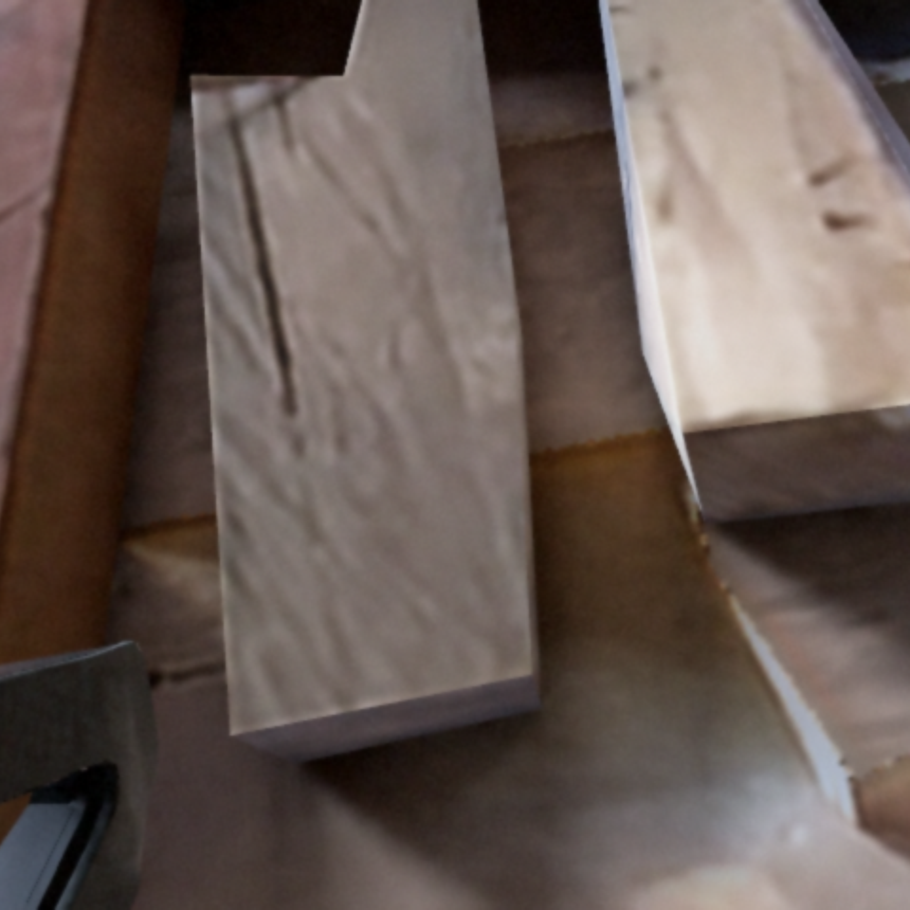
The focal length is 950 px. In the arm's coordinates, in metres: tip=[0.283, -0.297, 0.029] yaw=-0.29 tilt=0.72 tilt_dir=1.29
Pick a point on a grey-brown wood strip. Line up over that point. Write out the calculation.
Grey-brown wood strip: at (342, 391)
Where the gripper would land: (566, 799)
Gap right in the image: about -0.040 m
Gap up in the image: about 0.065 m
Image right, in the arm's axes = (cos(yaw), sin(yaw)) = (cos(-0.29), sin(-0.29)) = (0.958, -0.286)
Image up, in the arm's axes = (-sin(yaw), cos(yaw)) = (0.286, 0.958)
Move = gap right * image right + gap up * image up = -0.040 * (0.958, -0.286) + 0.065 * (0.286, 0.958) = (-0.020, 0.074) m
New position = tip + move = (0.283, -0.297) + (-0.020, 0.074) = (0.263, -0.223) m
Distance to move = sqrt((-0.020)^2 + 0.074^2) = 0.077 m
Already lined up (within 0.02 m)? 0.077 >= 0.02, so no
